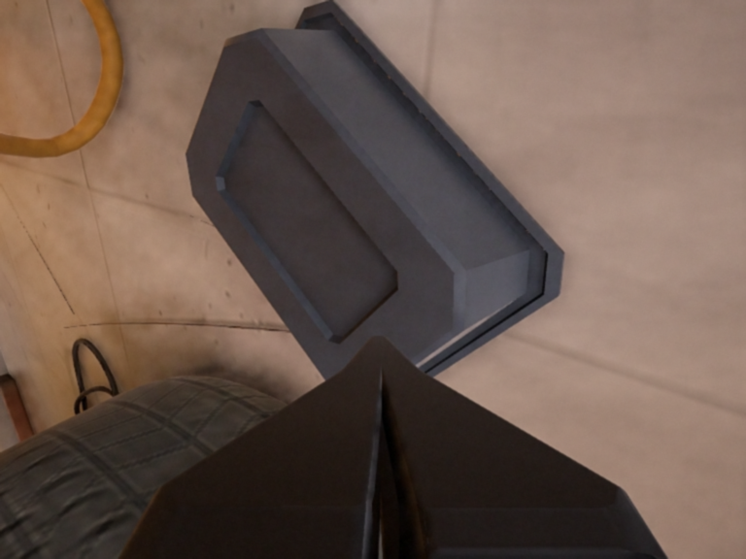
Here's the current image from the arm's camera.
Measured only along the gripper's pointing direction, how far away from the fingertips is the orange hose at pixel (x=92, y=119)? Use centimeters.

25.5 centimeters

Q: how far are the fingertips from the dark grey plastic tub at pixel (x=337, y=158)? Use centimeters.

8.1 centimeters

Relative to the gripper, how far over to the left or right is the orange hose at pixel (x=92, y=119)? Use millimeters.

Left: 229 millimeters

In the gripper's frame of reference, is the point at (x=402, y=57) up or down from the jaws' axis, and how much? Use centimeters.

Up: 8.3 centimeters

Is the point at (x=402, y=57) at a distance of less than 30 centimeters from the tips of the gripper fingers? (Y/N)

Y

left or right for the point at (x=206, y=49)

Left

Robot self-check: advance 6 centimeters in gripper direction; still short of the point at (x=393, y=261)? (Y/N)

N

